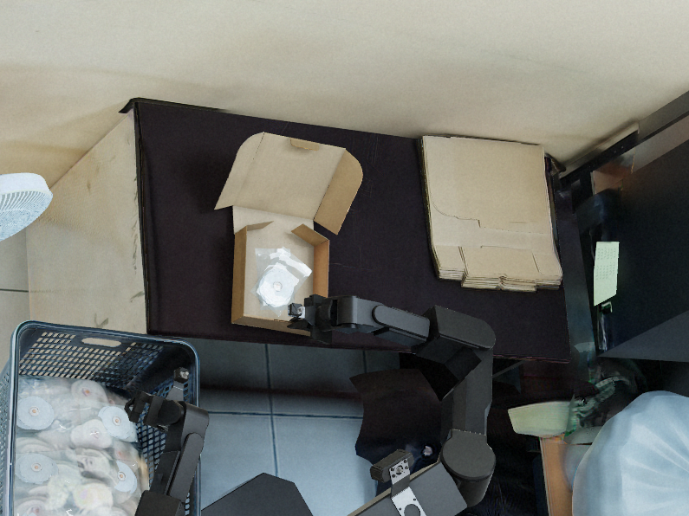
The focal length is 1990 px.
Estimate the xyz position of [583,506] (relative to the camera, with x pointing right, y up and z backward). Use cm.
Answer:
(59.3, -61.8, -493.5)

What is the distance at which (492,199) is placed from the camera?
4.88m

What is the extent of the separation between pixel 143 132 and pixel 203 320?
0.46 metres

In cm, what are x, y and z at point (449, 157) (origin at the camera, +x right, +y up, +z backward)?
(25.5, 24.6, -486.2)

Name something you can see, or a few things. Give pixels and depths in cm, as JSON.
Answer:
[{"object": "dark plastic basket", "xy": [178, 356], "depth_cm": 442.0}, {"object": "tied plastic sack", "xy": [666, 477], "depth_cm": 483.7}, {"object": "brown cardboard box", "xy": [276, 200], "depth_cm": 456.6}]

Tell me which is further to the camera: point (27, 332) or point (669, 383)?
point (669, 383)

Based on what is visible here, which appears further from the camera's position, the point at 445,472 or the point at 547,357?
the point at 547,357

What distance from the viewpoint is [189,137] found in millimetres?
4563

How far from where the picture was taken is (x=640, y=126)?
487.8 centimetres

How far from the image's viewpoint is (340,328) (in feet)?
14.20

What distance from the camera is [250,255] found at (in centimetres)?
451.4

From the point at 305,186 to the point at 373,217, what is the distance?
0.24 m

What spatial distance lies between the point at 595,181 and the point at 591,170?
0.120 feet

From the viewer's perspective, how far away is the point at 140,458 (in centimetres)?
448.3

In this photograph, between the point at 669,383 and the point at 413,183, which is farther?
the point at 669,383

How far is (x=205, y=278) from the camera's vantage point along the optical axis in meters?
4.46

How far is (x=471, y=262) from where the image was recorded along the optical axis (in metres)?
4.79

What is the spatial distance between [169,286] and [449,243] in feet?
2.44
